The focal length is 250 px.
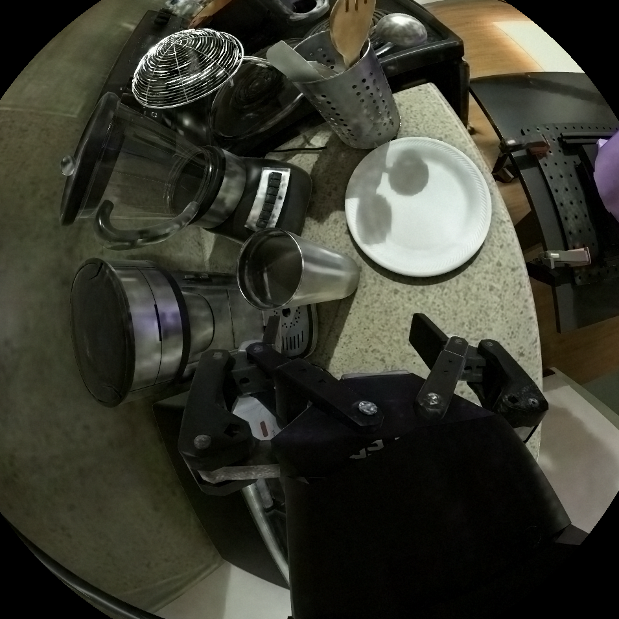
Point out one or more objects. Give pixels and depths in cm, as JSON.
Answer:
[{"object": "steel tumbler", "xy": [310, 279], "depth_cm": 23.2}, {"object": "white plate", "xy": [395, 212], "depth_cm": 34.7}, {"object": "steel utensil holder", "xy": [365, 130], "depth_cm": 30.2}, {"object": "blender", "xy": [280, 201], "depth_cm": 36.0}]

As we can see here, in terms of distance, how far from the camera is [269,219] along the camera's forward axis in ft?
1.196

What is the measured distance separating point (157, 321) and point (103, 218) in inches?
5.02

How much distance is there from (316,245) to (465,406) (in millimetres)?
222

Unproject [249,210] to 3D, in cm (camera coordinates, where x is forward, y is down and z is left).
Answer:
(36.1, -15.2, 9.1)

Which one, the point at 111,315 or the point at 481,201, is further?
the point at 481,201

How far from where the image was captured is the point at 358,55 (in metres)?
0.170

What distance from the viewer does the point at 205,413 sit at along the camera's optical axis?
0.239ft

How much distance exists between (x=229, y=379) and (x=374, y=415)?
0.224 ft

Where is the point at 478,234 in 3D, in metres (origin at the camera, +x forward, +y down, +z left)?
(0.278, -0.100, -0.229)

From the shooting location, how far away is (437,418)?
0.070 metres

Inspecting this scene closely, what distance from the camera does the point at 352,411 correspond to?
0.072 meters

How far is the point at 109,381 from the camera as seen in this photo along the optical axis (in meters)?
0.171

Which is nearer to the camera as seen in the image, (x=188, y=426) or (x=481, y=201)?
(x=188, y=426)

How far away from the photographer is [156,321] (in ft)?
0.576

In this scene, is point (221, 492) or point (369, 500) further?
point (221, 492)

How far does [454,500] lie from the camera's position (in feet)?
0.089
